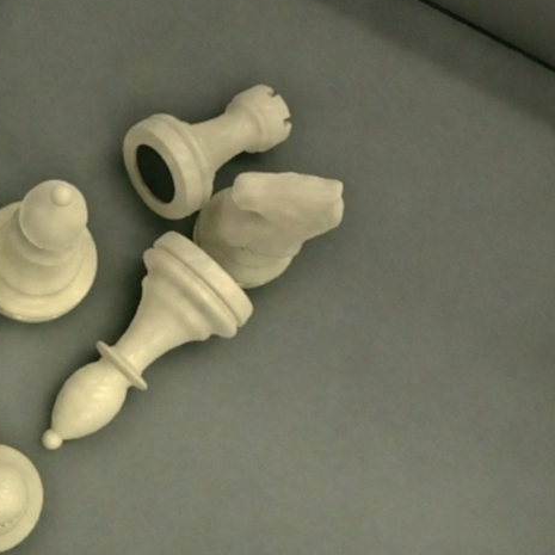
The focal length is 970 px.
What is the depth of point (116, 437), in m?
0.158
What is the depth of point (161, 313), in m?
0.152
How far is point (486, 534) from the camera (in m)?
0.170
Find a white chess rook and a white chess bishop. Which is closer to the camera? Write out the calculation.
White chess rook: at (165, 172), depth ≈ 16.1 cm
White chess bishop: at (38, 264), depth ≈ 14.1 cm
Depths: 14.1 < 16.1
Closer: white chess bishop
